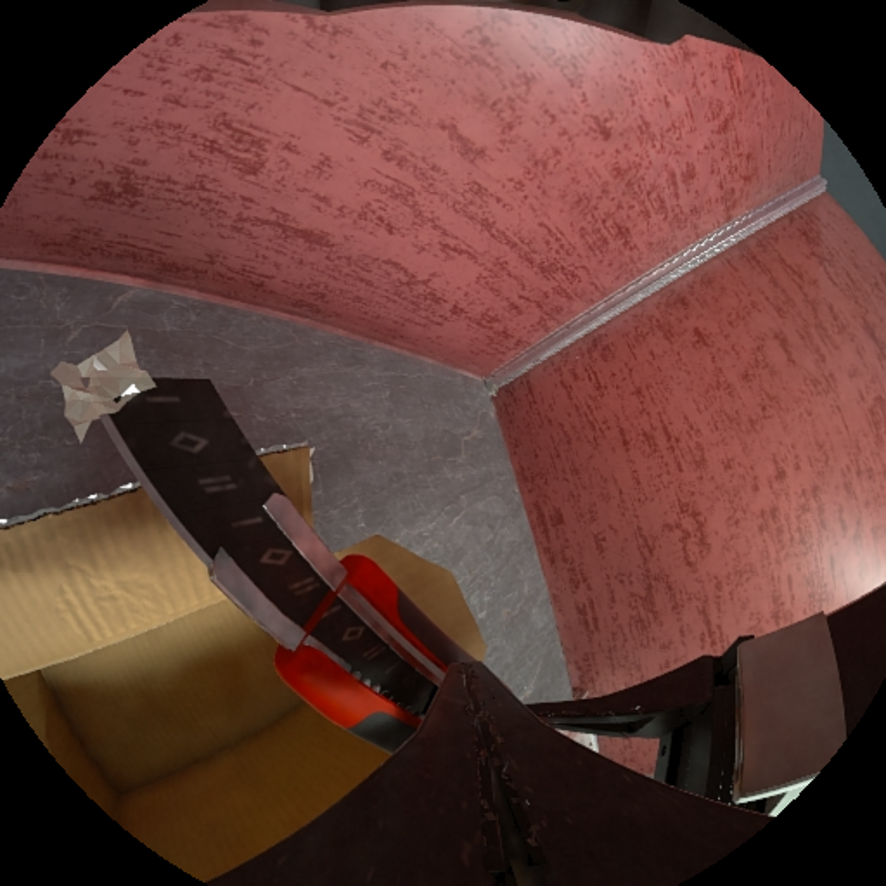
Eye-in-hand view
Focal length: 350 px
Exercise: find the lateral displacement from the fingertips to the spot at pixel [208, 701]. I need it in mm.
Left 200 millimetres
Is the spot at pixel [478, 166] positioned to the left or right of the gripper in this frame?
Right
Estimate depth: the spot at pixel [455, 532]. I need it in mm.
488 millimetres
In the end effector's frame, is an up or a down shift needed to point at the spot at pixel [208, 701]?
Down
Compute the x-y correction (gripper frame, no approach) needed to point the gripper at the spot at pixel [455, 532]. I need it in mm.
Right 14 millimetres; down 86 millimetres
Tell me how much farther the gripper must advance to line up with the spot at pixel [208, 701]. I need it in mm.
111 millimetres
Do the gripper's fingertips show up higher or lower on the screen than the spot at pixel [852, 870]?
Higher
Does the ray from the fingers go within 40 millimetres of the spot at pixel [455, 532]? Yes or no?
No
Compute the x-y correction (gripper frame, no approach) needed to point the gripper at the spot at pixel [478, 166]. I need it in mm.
Right 34 millimetres; up 355 millimetres
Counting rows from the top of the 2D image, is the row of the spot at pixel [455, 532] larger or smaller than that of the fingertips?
Smaller
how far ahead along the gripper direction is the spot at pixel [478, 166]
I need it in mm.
242 millimetres
